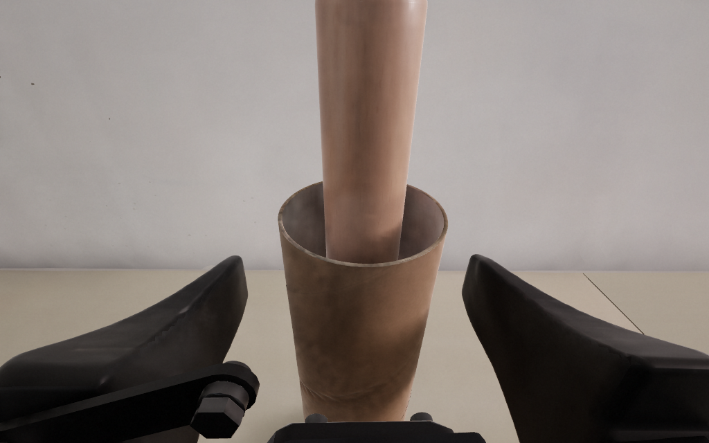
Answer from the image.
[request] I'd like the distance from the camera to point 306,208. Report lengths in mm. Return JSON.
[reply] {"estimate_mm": 107}
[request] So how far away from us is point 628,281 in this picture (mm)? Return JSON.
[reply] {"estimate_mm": 454}
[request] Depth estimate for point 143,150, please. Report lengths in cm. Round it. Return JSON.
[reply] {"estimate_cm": 37}
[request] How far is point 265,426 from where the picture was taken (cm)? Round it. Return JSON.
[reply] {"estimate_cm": 28}
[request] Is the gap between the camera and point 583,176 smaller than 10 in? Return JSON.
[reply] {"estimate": false}
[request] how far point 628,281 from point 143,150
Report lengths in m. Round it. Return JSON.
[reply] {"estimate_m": 0.70}
